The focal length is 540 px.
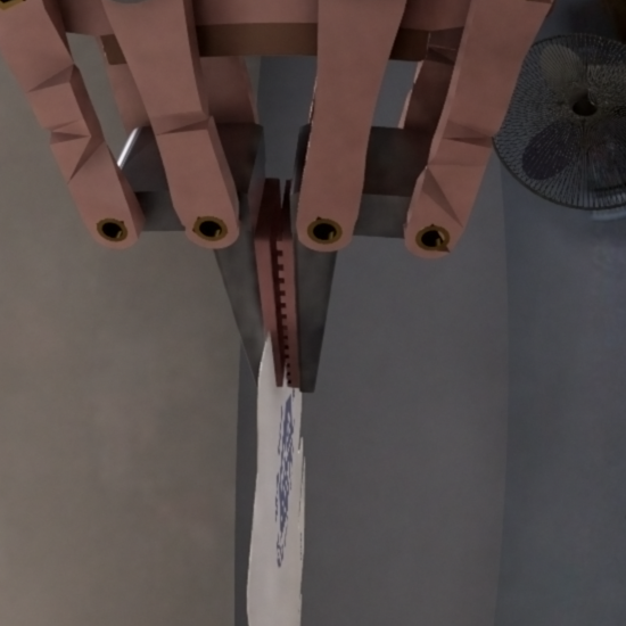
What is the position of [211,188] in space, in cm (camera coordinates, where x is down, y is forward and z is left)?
(-2.0, 8.5, 1.6)

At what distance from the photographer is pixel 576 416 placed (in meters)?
1.835

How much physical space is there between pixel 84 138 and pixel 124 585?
2.088 metres

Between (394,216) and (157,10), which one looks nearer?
(157,10)

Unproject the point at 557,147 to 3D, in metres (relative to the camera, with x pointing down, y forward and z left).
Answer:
(-0.578, 1.645, -0.809)

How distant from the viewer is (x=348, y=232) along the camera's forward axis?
0.091 meters

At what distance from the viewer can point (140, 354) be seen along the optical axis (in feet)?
6.525

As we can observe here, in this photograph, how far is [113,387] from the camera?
1.849m

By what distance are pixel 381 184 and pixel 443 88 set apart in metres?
0.025

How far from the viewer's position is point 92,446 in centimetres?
173.2

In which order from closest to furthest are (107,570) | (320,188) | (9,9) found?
(9,9) < (320,188) < (107,570)

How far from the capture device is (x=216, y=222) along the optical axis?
0.297ft

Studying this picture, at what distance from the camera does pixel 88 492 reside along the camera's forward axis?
5.527ft

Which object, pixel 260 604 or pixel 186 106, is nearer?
pixel 186 106

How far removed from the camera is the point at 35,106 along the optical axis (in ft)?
0.234

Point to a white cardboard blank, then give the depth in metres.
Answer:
[276, 403], 0.146 metres

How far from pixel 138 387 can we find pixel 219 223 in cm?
200.1
